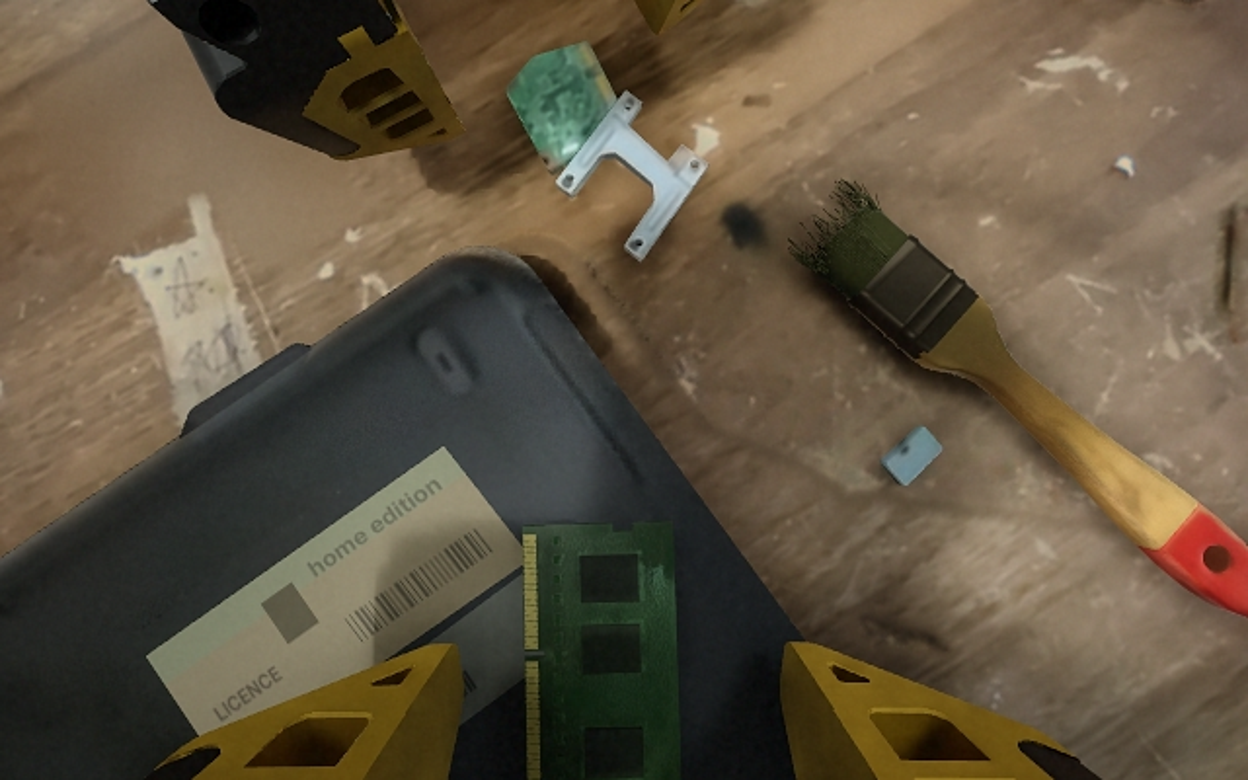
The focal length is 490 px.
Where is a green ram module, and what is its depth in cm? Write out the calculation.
Pixel: (580, 695)
Edges: (544, 652), (676, 650)
Span in pixels = sqrt((676 - 544)^2 + (652 - 650)^2) = 132 px
True span: about 2.6 cm
Distance = focal length * true span / span in pixels = 490 * 2.6 / 132 = 9.7 cm
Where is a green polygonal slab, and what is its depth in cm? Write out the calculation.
Pixel: (570, 108)
Edges: (540, 54), (586, 140)
Span in pixels = sqrt((586 - 540)^2 + (140 - 54)^2) = 98 px
True span: about 2.7 cm
Distance = focal length * true span / span in pixels = 490 * 2.7 / 98 = 13.5 cm
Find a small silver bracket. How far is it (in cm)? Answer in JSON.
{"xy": [671, 195], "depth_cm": 13.1}
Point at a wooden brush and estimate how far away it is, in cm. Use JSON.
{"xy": [903, 272], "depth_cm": 12.5}
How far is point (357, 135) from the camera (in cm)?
9.2
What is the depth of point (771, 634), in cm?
10.0
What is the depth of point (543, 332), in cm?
10.3
